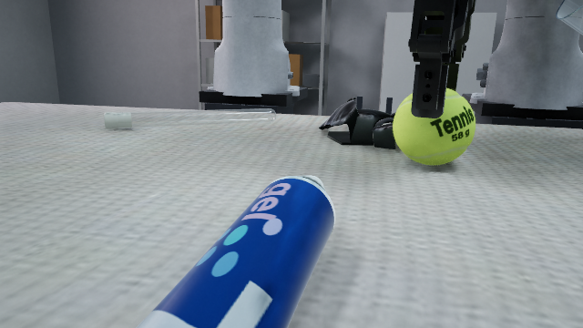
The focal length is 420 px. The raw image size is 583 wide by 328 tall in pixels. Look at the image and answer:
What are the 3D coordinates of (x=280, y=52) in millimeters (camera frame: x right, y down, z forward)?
(-21, -207, 771)

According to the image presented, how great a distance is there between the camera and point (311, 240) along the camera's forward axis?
14.7 centimetres

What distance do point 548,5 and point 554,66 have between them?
0.298ft

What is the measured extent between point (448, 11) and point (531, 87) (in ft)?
1.596

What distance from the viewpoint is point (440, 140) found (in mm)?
319

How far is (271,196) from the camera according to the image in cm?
16.1

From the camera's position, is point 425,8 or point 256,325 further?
point 425,8

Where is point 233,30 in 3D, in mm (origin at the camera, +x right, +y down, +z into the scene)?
(-104, -241, 750)

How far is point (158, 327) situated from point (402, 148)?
0.281 metres

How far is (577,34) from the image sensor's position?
64.9 cm

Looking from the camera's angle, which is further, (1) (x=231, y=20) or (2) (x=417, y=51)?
(1) (x=231, y=20)

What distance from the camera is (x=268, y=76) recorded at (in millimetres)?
764

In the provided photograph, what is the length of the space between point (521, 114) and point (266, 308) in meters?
0.686

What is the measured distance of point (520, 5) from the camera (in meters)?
0.657

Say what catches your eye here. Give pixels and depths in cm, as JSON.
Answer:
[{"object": "black strap", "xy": [366, 127], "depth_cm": 40.4}, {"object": "clear test tube", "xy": [145, 122], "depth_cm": 48.5}]

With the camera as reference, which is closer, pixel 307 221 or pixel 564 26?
pixel 307 221

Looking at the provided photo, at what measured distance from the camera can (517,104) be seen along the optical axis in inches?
26.23

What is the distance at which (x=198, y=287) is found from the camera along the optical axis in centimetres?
11.0
